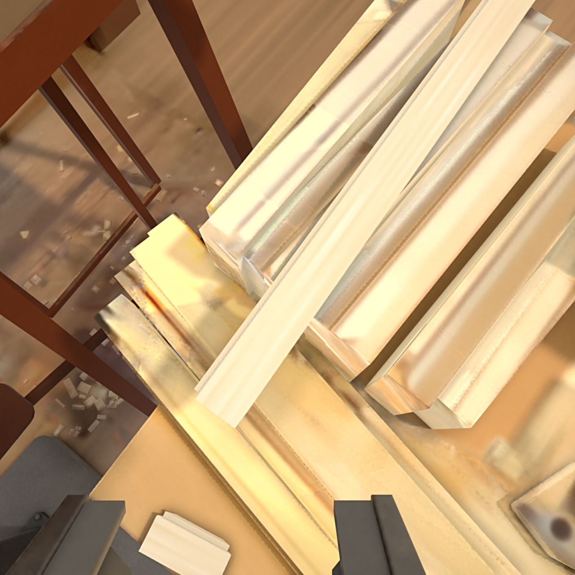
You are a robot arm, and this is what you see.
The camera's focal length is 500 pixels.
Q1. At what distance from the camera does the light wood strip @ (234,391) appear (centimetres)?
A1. 21.0 centimetres

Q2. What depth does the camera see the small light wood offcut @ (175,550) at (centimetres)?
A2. 28.0 centimetres

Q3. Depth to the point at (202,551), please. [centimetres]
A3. 27.9 centimetres

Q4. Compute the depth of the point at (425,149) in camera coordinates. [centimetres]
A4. 24.5 centimetres

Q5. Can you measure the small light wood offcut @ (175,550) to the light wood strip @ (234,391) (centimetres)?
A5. 13.2 centimetres

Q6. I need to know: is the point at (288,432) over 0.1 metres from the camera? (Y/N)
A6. Y

